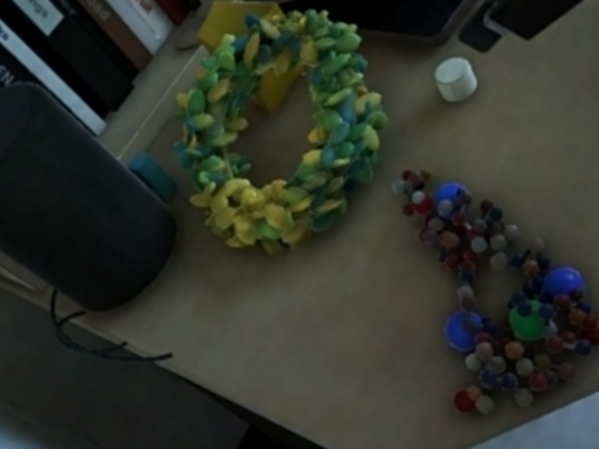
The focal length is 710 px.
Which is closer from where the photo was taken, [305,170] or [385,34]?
[305,170]

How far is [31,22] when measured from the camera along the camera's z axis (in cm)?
62.7

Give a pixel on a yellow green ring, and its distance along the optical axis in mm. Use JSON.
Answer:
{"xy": [322, 198], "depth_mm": 477}

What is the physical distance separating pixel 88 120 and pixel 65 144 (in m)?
0.21

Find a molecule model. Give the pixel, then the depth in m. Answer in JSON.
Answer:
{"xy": [552, 290], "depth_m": 0.377}

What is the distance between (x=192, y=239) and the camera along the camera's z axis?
56.5cm

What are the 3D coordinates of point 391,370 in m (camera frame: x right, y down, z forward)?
(0.054, 0.085, 0.409)

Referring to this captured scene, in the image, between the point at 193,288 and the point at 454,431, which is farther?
the point at 193,288

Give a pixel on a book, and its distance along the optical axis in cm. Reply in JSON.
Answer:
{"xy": [54, 86], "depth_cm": 65.3}

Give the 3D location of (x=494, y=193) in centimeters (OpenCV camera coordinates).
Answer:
(12.4, -2.0, 44.7)

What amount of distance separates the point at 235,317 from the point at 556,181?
0.762 ft

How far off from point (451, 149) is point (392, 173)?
4.4 centimetres

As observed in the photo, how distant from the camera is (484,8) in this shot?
0.41 metres

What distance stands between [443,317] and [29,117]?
0.962 ft

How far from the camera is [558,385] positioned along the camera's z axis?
0.36 meters

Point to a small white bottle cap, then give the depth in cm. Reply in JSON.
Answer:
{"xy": [455, 74], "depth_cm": 49.9}

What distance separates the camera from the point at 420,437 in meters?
0.38

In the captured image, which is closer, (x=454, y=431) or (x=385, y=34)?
(x=454, y=431)

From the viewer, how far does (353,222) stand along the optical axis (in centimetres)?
49.1

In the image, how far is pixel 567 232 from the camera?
15.94 inches

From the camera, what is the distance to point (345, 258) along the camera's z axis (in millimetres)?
476

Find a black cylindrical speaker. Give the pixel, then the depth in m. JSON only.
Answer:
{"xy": [11, 144], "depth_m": 0.458}
